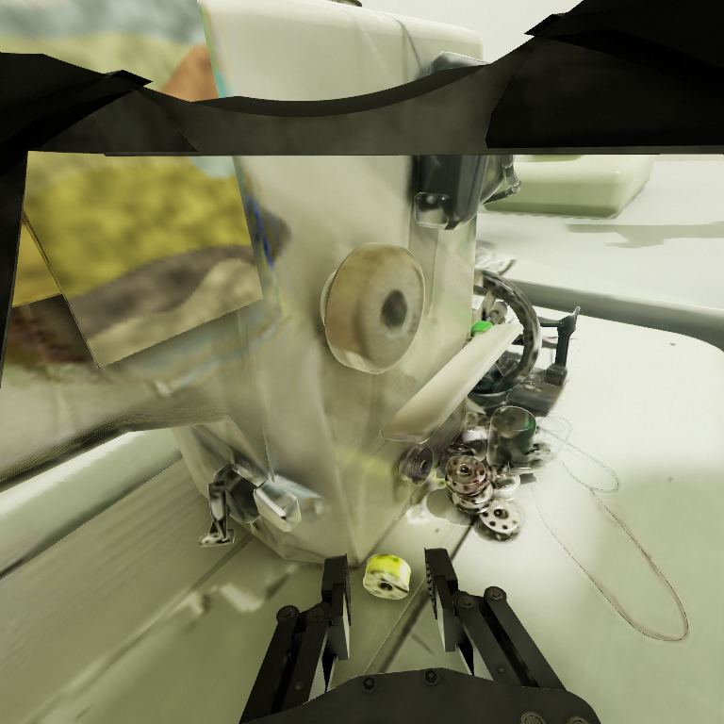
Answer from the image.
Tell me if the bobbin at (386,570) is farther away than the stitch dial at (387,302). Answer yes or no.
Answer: Yes.
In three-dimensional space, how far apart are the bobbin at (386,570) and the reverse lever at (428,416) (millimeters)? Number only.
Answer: 72
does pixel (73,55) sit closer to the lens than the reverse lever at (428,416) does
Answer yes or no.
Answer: Yes.
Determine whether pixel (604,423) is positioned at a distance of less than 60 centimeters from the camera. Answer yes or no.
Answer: Yes.
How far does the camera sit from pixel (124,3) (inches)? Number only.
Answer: 3.0
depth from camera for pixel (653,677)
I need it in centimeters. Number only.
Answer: 15.3
